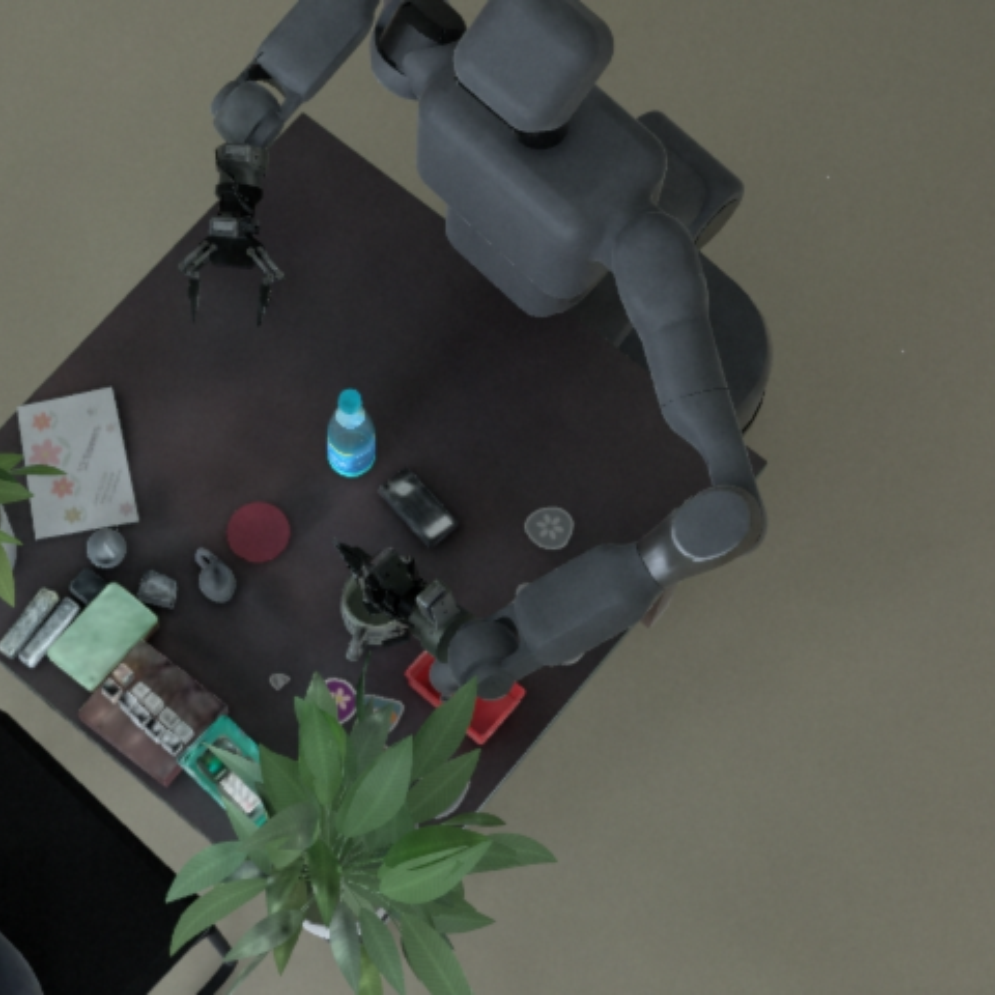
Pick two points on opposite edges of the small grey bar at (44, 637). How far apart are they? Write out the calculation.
True span ≈ 11.2 cm
Opposite edges: (24, 663), (74, 601)
Span in pixels = √((74 − 24)² + (663 − 601)²) = 80 px
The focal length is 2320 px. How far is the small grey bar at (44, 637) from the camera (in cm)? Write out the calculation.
Depth = focal length × true span / span in pixels = 2320 × 11.2 / 80 = 324.8 cm
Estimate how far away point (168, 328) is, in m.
3.448
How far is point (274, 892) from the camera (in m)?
2.892
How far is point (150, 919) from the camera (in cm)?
340.3
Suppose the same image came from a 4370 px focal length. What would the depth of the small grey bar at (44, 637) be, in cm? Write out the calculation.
Depth = focal length × true span / span in pixels = 4370 × 11.2 / 80 = 611.8 cm
